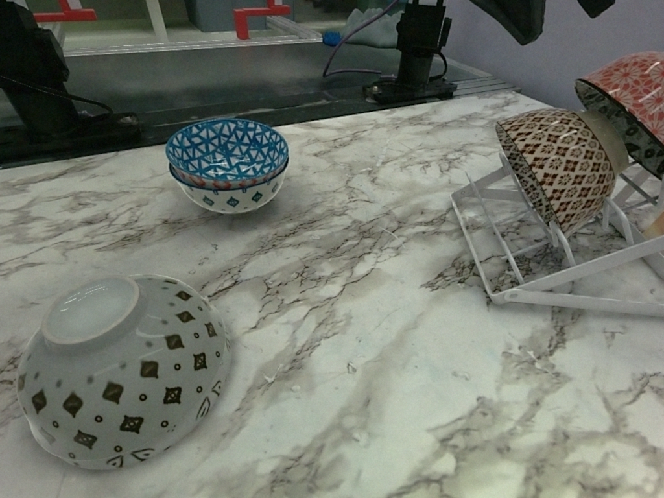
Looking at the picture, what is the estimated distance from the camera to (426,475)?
18.8 centimetres

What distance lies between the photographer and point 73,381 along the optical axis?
0.533 feet

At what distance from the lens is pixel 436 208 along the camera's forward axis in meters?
0.383

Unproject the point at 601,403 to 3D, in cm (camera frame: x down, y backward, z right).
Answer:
(10.6, -22.3, 18.6)

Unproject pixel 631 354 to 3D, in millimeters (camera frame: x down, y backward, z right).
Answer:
(82, -252, 233)

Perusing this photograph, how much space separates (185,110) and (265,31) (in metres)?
1.500

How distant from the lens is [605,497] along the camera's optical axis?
184mm

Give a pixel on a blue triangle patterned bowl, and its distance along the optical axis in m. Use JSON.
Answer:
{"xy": [224, 145], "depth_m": 0.370}

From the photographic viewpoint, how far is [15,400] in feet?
0.685

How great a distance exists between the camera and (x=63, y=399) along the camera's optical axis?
161 mm

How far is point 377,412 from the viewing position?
0.698 feet

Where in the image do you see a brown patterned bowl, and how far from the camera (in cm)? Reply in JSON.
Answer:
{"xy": [572, 187], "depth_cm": 22.9}

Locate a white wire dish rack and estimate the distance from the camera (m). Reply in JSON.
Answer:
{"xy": [591, 267], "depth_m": 0.244}

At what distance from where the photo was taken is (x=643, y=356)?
0.251 meters

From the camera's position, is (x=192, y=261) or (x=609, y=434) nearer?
(x=609, y=434)

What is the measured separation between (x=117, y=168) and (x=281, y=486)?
417 millimetres

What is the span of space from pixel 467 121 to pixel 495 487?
56.2 centimetres

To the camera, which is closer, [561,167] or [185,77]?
[561,167]

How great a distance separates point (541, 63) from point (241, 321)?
831 mm

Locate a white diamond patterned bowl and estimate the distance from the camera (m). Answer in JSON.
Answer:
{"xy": [123, 336], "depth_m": 0.173}

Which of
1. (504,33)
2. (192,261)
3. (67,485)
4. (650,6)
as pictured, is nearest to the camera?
(67,485)
